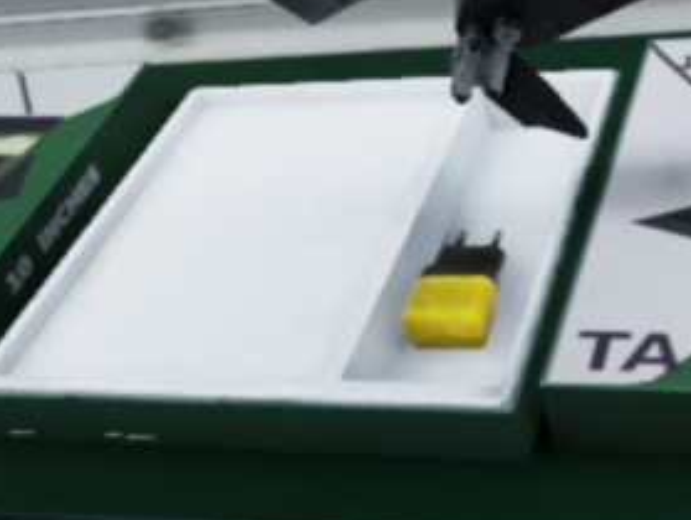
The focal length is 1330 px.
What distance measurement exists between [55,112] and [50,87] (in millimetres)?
36

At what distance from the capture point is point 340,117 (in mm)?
759

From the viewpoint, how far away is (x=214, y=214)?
2.336 feet

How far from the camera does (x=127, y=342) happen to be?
0.642m

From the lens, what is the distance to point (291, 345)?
60.7cm

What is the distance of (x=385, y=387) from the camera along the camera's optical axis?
1.815ft

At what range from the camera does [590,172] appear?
0.643 meters

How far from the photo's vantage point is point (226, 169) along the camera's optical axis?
0.745 m

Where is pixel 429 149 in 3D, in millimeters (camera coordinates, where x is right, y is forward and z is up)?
(44, 690, 57)

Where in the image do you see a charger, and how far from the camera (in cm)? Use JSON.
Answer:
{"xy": [464, 288], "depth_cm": 60.3}

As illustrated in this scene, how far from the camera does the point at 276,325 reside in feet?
2.039

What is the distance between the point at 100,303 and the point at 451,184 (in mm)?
186

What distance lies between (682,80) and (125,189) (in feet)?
0.995

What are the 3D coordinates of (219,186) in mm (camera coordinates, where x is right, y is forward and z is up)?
(-67, 733, 39)
